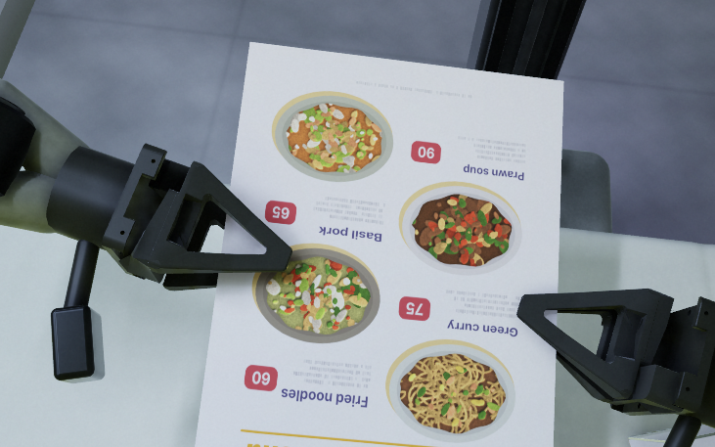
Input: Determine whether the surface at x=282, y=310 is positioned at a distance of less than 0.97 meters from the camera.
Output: Yes.
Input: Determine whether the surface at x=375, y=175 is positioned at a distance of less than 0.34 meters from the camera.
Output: No.
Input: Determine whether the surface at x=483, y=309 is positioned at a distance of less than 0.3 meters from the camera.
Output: No.
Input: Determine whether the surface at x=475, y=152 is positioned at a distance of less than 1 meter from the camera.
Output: Yes.
